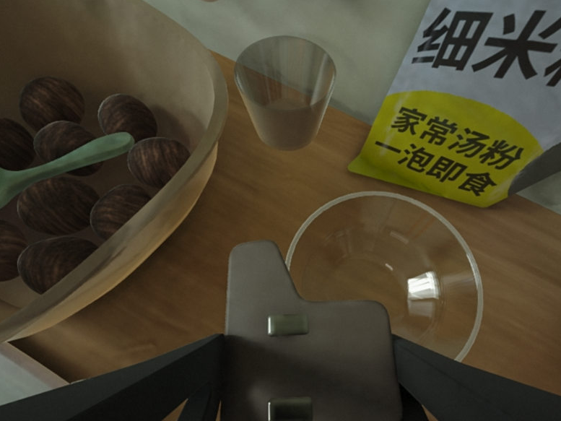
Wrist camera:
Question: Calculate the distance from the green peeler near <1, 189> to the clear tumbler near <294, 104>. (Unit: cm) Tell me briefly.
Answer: I'd say 23.9 cm.

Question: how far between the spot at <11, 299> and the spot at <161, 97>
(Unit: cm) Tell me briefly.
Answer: Around 19.0 cm.

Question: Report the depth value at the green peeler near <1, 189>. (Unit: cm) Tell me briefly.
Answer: About 23.8 cm.

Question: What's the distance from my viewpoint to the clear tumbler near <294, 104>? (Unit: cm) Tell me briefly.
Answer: Close to 31.0 cm.

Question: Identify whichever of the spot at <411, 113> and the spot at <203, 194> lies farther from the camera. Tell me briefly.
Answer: The spot at <203, 194> is the more distant one.

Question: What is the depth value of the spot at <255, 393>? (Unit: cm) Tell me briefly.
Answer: That's 8.3 cm.

